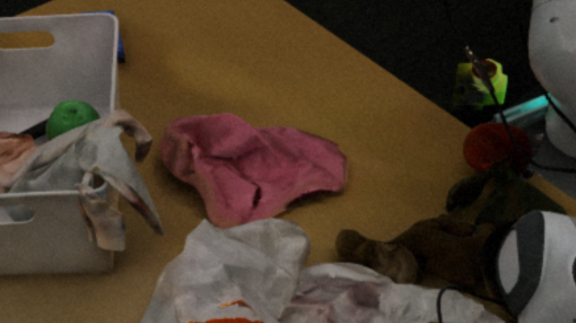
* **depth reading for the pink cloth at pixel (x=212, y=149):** 6.3 ft.
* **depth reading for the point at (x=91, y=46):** 6.5 ft.
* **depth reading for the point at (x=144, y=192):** 5.7 ft.
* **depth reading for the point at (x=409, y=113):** 6.6 ft.
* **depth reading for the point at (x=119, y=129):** 5.7 ft.
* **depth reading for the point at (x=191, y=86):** 6.8 ft.
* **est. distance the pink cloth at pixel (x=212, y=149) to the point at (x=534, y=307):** 2.3 ft.
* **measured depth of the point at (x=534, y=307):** 4.3 ft.
